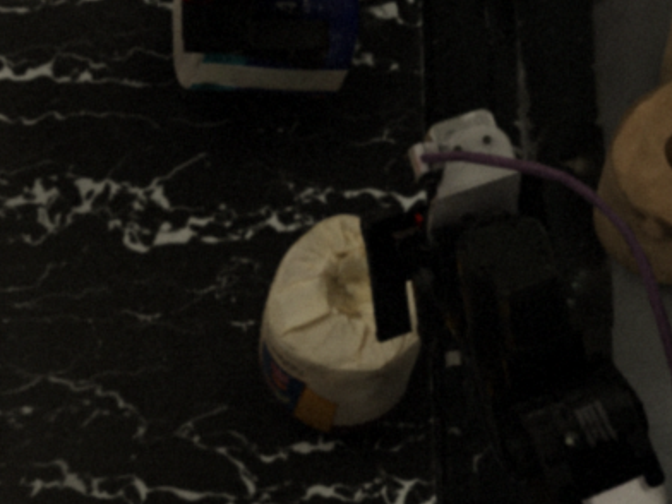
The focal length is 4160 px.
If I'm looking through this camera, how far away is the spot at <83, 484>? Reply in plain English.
The depth is 2.9 m.

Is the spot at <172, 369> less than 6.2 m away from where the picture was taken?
Yes.

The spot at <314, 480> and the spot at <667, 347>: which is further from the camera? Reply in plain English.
The spot at <314, 480> is the more distant one.

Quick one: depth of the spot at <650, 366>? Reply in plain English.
The camera is 2.9 m from the spot at <650, 366>.

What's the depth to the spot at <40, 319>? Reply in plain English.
Around 2.9 m.

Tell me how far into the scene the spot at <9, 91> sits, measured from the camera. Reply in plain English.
The camera is 3.0 m from the spot at <9, 91>.

